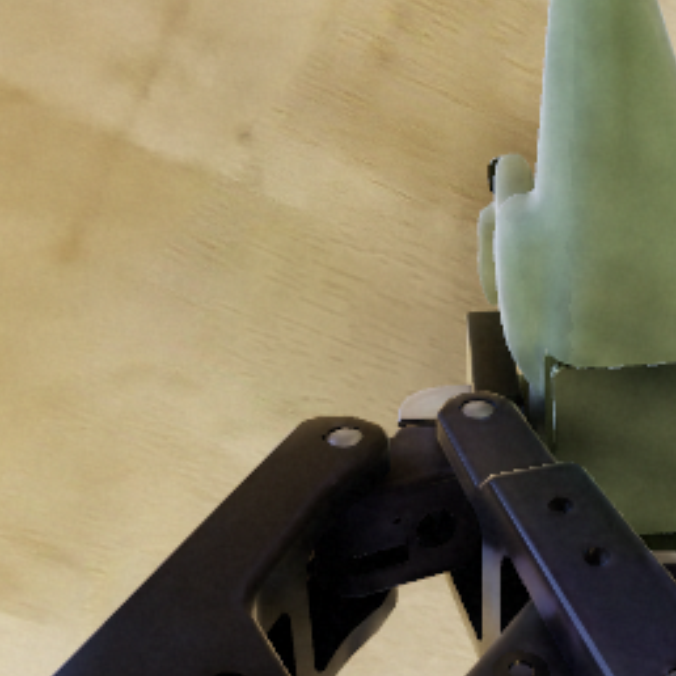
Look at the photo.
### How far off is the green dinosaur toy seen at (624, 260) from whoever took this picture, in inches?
4.7 inches

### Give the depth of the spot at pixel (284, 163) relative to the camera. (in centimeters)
19.2 centimeters

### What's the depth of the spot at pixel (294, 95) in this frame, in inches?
7.3 inches

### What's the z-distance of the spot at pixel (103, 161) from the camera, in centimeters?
19.6 centimeters

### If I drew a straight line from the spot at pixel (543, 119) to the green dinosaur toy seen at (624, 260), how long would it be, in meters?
0.029 meters

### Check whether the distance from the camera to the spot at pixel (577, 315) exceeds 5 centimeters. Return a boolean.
true

